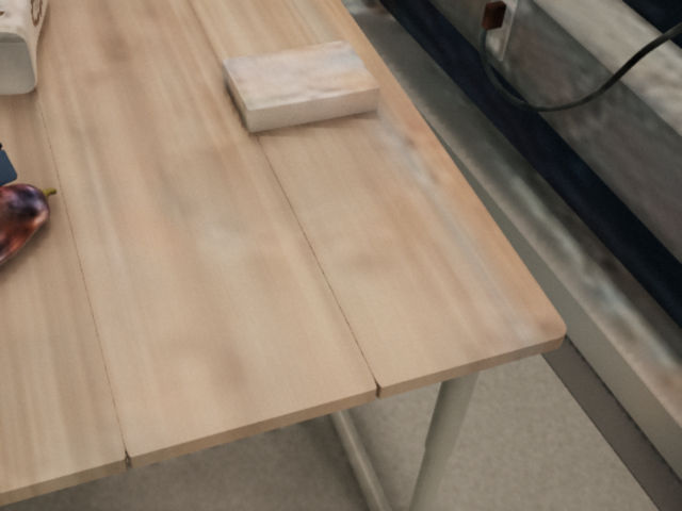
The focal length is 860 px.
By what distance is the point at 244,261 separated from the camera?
0.59m

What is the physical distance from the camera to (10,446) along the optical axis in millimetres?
483

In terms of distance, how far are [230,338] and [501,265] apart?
200mm

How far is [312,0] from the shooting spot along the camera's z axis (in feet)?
2.75

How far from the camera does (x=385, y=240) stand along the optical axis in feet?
2.03

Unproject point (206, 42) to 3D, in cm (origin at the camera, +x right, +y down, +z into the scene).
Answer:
(-12.2, -19.3, 77.5)

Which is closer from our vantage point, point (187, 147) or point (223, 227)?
point (223, 227)

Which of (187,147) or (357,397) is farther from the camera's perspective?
(187,147)

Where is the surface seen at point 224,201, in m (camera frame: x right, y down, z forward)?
(-0.086, -0.040, 0.633)

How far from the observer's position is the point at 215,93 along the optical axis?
28.48 inches

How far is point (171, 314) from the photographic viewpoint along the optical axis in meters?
0.56

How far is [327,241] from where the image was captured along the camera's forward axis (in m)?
0.61

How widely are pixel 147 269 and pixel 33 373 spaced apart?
0.341 ft

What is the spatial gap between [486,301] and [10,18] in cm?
42.7

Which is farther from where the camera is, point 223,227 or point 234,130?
point 234,130

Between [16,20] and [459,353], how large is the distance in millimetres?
430

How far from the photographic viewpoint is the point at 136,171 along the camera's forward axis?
2.127ft
